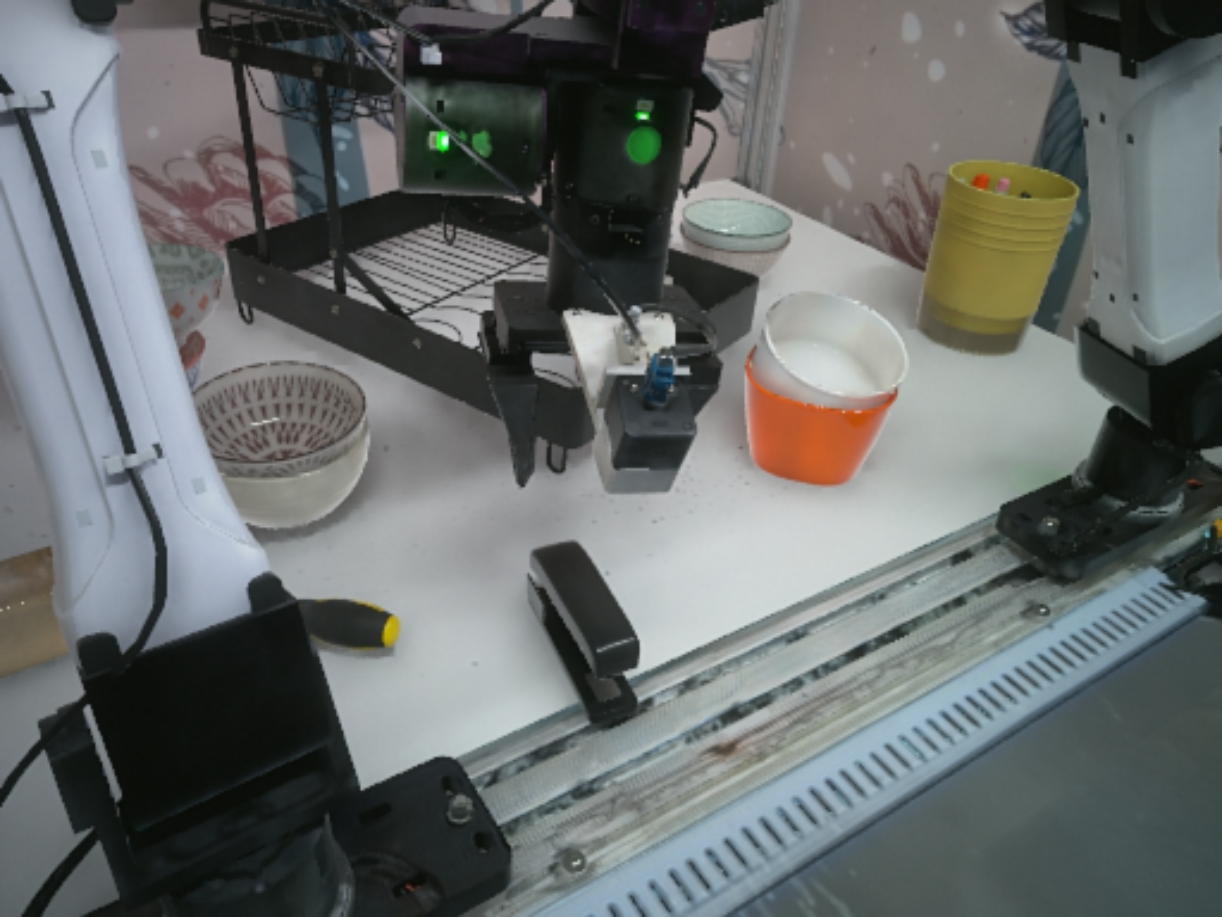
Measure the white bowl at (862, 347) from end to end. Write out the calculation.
Real size ~ 10.6 cm
Edge pixels: (762, 329), (905, 377)
Size in the image = sqrt((905 - 762)**2 + (377 - 329)**2) = 151 px
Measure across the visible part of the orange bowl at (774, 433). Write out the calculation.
Real size ~ 9.7 cm
Edge pixels: (745, 404), (875, 443)
Size in the image = sqrt((875 - 745)**2 + (443 - 404)**2) = 136 px
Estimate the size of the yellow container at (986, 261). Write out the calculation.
Real size ~ 18.8 cm
Edge pixels: (973, 355), (1017, 164)
Size in the image = sqrt((1017 - 973)**2 + (355 - 164)**2) = 196 px
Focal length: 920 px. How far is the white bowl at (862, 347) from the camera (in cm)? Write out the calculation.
Depth = focal length * real size / size in the image = 920 * 10.6 / 151 = 64.6 cm
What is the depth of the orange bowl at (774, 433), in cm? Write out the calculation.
Depth = focal length * real size / size in the image = 920 * 9.7 / 136 = 65.6 cm
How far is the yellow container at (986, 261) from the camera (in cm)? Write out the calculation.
Depth = focal length * real size / size in the image = 920 * 18.8 / 196 = 88.2 cm
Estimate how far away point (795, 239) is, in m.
1.116
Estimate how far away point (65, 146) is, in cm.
26.3
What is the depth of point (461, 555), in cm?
60.3
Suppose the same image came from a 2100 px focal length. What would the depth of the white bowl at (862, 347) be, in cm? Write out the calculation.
Depth = focal length * real size / size in the image = 2100 * 10.6 / 151 = 147.4 cm
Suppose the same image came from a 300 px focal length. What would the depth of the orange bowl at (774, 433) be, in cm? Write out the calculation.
Depth = focal length * real size / size in the image = 300 * 9.7 / 136 = 21.4 cm
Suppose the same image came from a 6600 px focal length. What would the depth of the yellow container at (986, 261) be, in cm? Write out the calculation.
Depth = focal length * real size / size in the image = 6600 * 18.8 / 196 = 633.1 cm
